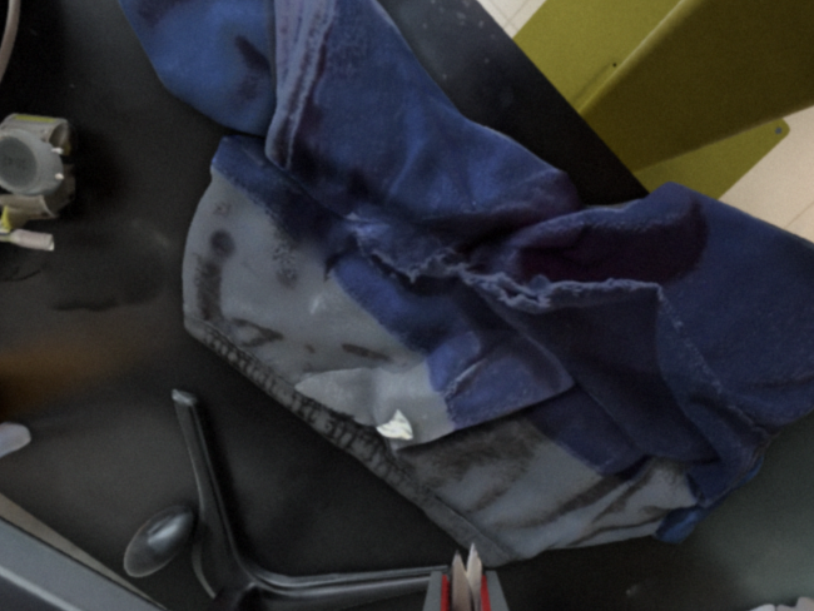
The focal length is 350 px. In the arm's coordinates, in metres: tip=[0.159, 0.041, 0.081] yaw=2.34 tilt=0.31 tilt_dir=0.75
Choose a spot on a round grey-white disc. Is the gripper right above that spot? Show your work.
Round grey-white disc: pixel (15, 162)
Spot straight below the gripper: (460, 454)
Gap right in the image ≈ -0.280 m
Gap up in the image ≈ 0.202 m
Image right, in the arm's axes = (cos(yaw), sin(yaw)) = (cos(2.34), sin(2.34)) = (-0.696, 0.718)
Image up, in the arm's axes = (-sin(yaw), cos(yaw)) = (-0.718, -0.696)
Move = gap right * image right + gap up * image up = -0.280 * (-0.696, 0.718) + 0.202 * (-0.718, -0.696) = (0.050, -0.342) m
Goal = tip + move = (0.159, 0.041) + (0.050, -0.342) = (0.209, -0.301) m
Distance to move = sqrt(0.050^2 + (-0.342)^2) = 0.346 m
Lined up (within 0.02 m)? 0.346 >= 0.02, so no
